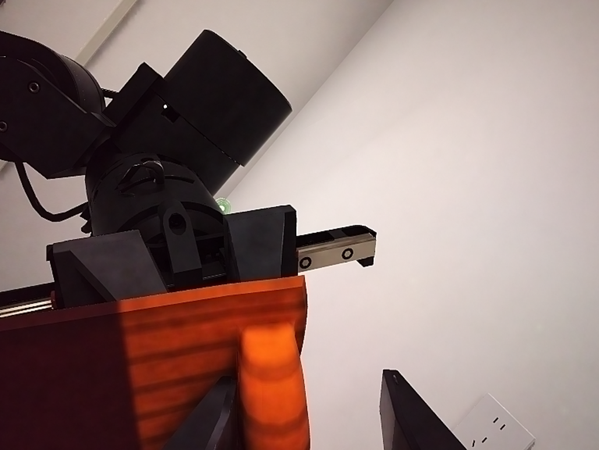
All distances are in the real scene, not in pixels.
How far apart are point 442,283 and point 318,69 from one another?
888mm

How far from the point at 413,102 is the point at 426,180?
0.259 metres

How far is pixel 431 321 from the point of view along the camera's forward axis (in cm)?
82.8

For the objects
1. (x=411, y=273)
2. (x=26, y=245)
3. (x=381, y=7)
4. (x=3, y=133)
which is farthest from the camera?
(x=381, y=7)

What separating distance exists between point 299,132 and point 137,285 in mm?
1356

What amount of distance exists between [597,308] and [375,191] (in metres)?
0.523

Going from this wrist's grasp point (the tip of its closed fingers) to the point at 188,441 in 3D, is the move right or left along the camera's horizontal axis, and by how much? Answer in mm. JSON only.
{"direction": "left", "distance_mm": 20}

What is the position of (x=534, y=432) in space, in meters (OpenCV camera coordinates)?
(0.301, 0.265, 0.639)

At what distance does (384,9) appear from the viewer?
151.5 centimetres

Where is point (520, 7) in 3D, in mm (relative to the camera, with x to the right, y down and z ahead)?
(488, -479, 1102)

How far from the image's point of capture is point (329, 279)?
3.441ft

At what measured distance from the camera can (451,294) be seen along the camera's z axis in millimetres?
830

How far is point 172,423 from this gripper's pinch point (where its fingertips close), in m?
0.028

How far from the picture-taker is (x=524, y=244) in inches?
31.08

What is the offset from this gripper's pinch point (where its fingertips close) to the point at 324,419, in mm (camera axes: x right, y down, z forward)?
(42, 303, 765)

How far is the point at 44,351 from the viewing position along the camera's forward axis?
8.6cm

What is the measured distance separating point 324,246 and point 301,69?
1360 mm

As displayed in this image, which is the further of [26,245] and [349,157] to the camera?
[26,245]

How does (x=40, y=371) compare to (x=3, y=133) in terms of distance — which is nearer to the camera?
(x=40, y=371)

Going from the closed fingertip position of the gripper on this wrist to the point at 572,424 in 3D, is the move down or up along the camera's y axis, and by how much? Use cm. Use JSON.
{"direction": "down", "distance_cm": 21.1}

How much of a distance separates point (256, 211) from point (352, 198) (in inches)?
38.29

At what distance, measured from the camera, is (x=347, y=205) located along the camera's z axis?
1141 millimetres

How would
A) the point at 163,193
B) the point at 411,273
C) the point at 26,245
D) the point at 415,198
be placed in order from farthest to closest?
1. the point at 26,245
2. the point at 415,198
3. the point at 411,273
4. the point at 163,193

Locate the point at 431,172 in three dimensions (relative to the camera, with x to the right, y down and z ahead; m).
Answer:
(0.268, -0.107, 1.014)

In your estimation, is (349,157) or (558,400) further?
(349,157)

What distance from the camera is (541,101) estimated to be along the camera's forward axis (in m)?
0.921

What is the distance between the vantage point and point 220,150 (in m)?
0.249
